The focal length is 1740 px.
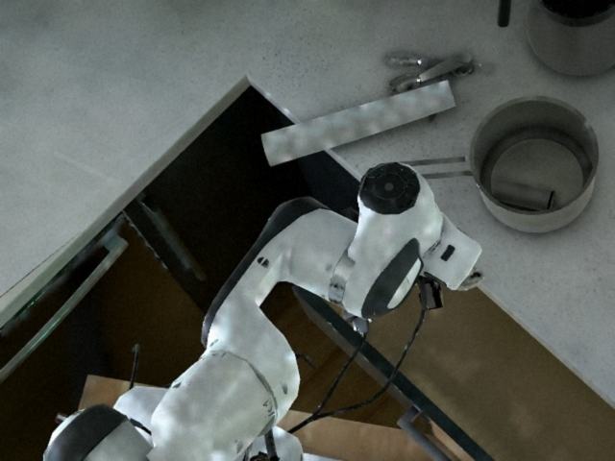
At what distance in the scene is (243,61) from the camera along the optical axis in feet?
8.423

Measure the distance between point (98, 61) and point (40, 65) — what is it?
0.294ft

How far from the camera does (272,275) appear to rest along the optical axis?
2011mm

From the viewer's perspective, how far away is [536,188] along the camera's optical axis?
7.855ft

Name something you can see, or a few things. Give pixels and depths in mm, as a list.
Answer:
- metallic cylinder [518,193]: 2393 mm
- metal pot [542,133]: 2448 mm
- metal utensils [410,82]: 2509 mm

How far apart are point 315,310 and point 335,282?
45.9 cm

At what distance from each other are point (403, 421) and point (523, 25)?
0.595 meters

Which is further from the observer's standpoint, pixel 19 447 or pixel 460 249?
pixel 19 447

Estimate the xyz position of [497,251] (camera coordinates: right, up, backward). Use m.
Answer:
(0.262, -0.029, -2.407)

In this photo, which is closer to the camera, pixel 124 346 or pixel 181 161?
pixel 181 161

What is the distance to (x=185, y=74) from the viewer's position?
2576mm

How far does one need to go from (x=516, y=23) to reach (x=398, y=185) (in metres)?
0.612

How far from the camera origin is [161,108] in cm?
256.4

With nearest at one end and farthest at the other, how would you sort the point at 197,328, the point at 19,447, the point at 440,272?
the point at 440,272
the point at 19,447
the point at 197,328

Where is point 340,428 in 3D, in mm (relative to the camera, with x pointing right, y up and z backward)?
(48, -289, -2540)

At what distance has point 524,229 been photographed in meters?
2.384

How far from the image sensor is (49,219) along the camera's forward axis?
2534 mm

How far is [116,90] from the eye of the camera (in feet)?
8.484
